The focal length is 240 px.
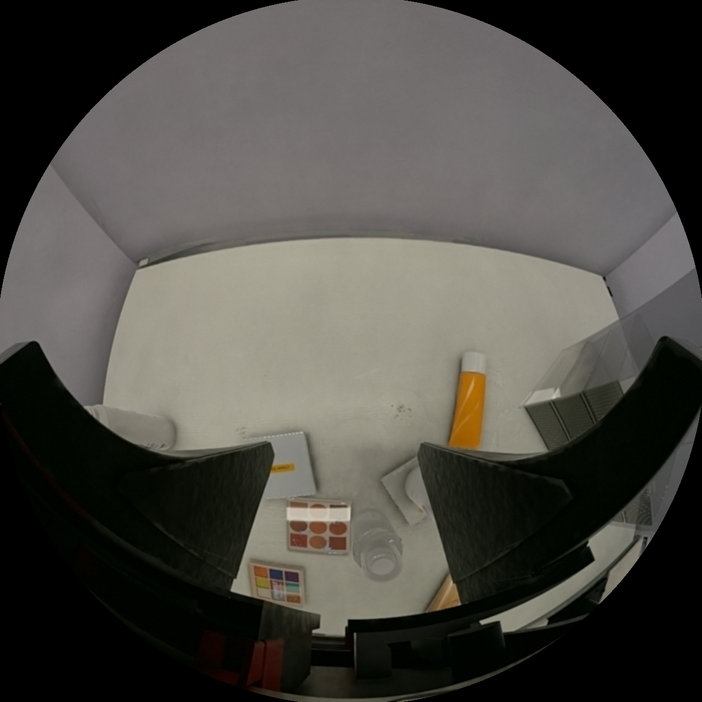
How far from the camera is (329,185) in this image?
0.927 feet

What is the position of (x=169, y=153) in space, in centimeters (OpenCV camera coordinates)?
(-23.6, -25.6, 18.0)

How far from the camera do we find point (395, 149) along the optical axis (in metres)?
0.228

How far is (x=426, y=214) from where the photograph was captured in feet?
1.095

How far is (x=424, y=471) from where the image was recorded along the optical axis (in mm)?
103

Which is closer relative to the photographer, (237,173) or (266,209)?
(237,173)

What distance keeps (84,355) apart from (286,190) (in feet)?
1.433

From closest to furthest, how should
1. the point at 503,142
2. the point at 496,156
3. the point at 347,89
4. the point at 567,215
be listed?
the point at 347,89 → the point at 503,142 → the point at 496,156 → the point at 567,215

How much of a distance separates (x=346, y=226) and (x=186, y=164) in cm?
26.9

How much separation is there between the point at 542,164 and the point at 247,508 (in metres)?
0.473

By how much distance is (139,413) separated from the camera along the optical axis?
204mm

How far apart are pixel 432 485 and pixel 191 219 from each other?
1.489 feet

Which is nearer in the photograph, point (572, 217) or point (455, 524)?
point (455, 524)

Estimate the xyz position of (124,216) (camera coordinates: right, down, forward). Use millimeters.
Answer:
(-389, -230, 243)

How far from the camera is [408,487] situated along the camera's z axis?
21.8cm

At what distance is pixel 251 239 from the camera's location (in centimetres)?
37.1

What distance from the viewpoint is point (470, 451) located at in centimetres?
7.2
